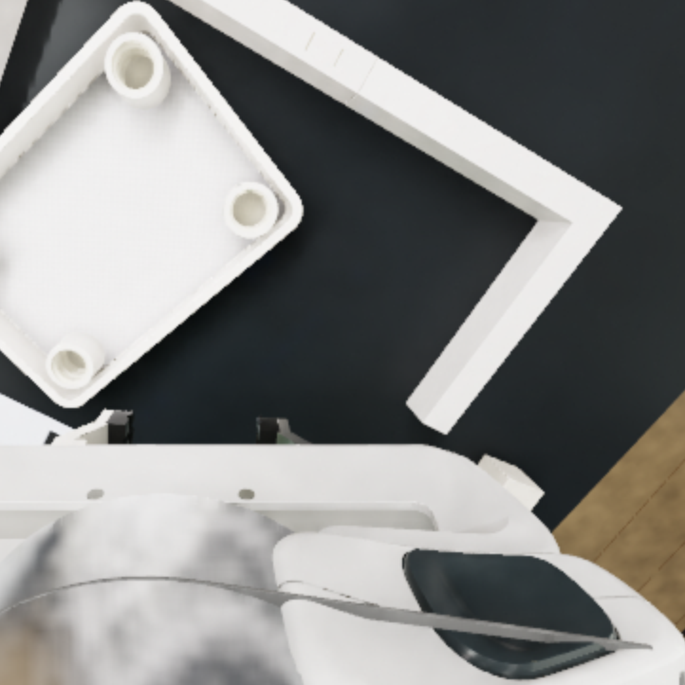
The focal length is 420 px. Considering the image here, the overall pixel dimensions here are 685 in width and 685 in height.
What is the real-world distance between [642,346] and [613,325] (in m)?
0.03

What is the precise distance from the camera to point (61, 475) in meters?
0.12

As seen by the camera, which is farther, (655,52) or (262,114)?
(655,52)

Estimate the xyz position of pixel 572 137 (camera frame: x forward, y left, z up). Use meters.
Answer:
(0.317, -0.127, 0.133)

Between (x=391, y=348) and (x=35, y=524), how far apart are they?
0.865ft

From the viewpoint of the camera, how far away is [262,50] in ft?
0.76

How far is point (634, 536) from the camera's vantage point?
5.243ft

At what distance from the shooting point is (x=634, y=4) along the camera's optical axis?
30.0 cm

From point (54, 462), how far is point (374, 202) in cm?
24.5

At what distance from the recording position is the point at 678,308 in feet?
1.26

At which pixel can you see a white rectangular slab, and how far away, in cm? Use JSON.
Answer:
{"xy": [126, 148], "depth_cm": 22.7}

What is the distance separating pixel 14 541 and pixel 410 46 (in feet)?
1.03

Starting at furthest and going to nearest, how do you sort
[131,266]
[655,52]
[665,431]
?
[665,431] → [655,52] → [131,266]

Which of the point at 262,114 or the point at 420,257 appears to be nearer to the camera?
the point at 262,114

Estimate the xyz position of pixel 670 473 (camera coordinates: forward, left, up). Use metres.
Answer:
(1.541, -0.806, -0.340)

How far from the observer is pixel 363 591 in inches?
2.93

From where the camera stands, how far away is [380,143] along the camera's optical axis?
281 mm

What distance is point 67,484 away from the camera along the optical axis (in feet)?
0.37
